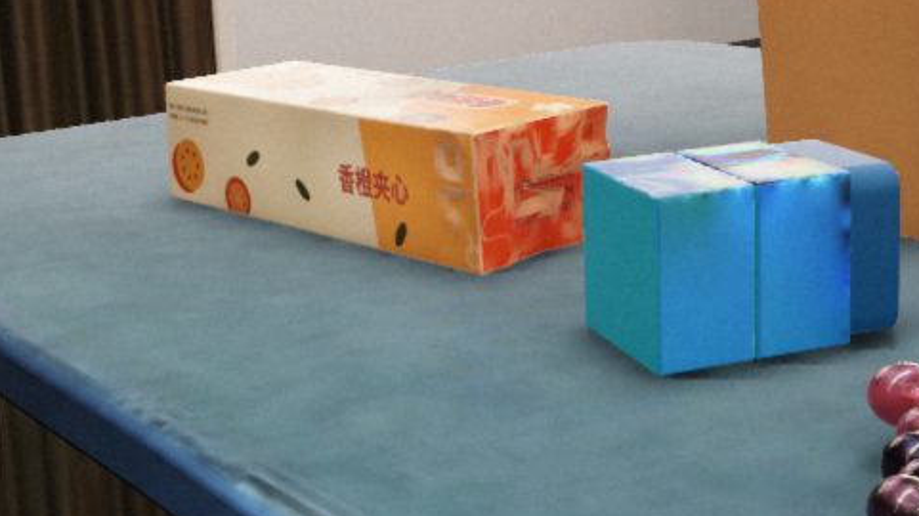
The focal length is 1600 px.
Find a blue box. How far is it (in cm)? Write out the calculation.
Pixel: (723, 226)
Endpoints: (584, 274), (899, 233)
Size in the image = √((899 − 584)² + (274 − 233)²) = 318 px
Real size ≈ 10.9 cm
Distance from the camera = focal length × real size / size in the image = 1600 × 10.9 / 318 = 54.8 cm
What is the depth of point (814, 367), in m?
0.53
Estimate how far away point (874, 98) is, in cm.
67.4
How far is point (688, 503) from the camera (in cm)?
43.3
